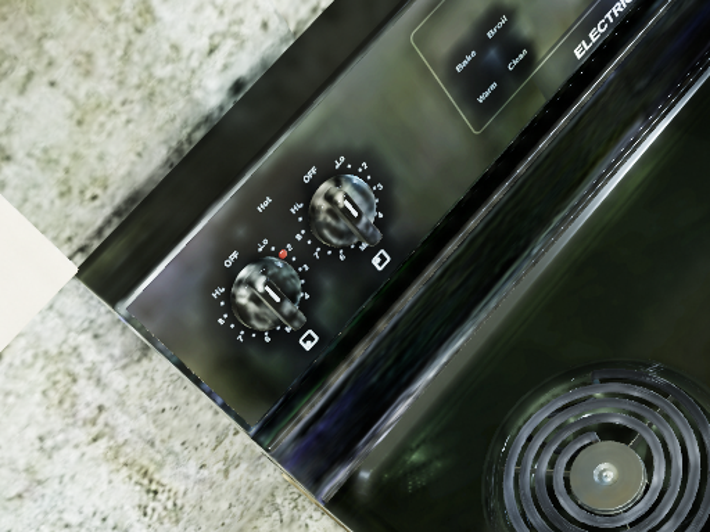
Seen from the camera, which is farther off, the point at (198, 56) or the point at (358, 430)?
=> point at (358, 430)
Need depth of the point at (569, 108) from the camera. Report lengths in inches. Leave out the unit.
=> 36.9
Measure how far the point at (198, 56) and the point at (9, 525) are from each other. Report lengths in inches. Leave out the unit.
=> 13.8
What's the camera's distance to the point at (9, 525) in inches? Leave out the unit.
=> 33.8
